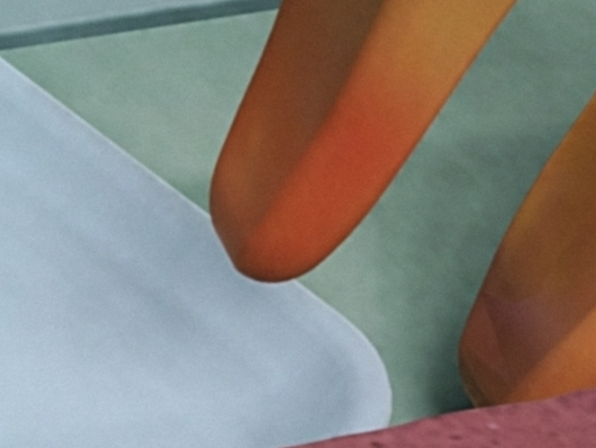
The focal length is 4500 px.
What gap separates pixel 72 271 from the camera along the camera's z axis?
0.498 m

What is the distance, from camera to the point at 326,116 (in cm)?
43.6

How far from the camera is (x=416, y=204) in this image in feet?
1.726

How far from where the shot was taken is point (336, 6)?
1.447ft

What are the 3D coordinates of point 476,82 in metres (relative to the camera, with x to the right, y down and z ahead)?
(0.022, -0.017, 0.557)

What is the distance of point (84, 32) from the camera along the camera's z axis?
0.569 m

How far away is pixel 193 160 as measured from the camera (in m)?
0.535

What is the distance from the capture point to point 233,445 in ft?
1.533

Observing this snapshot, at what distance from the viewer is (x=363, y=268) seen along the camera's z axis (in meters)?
0.511

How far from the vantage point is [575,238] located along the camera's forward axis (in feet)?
1.512
